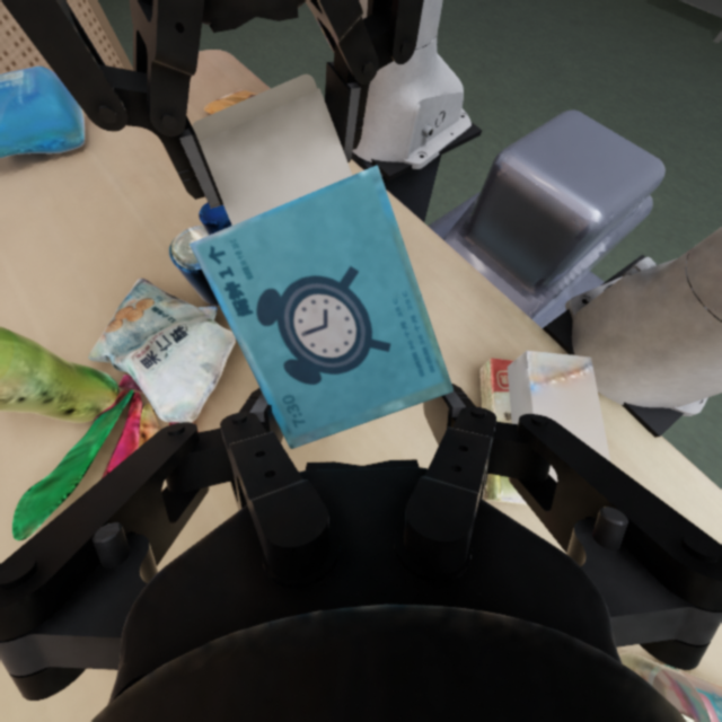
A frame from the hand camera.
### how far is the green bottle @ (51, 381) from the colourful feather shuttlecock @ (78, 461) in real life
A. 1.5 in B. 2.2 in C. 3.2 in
C

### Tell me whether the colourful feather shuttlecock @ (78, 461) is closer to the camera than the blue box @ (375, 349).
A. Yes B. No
B

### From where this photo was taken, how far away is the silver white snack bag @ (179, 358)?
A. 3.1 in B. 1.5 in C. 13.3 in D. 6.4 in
C

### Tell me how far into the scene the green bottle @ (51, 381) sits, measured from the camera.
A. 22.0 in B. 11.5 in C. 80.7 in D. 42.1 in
B

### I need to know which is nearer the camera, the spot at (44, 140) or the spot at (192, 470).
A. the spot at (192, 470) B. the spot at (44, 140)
A

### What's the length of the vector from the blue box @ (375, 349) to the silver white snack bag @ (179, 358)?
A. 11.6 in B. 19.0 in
A

